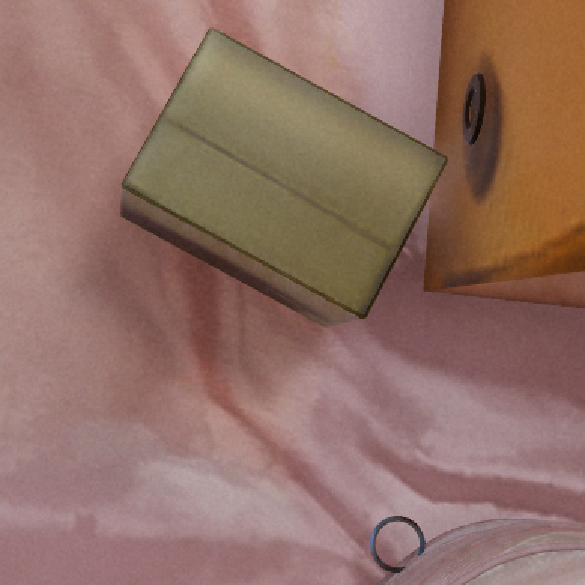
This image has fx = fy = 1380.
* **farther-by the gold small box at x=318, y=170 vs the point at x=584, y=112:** 4.7 cm
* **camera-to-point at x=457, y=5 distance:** 33.7 cm
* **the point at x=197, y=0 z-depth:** 34.4 cm
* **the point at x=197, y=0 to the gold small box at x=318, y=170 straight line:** 7.8 cm
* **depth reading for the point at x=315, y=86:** 29.1 cm
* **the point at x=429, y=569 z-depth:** 31.7 cm
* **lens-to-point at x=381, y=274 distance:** 29.0 cm
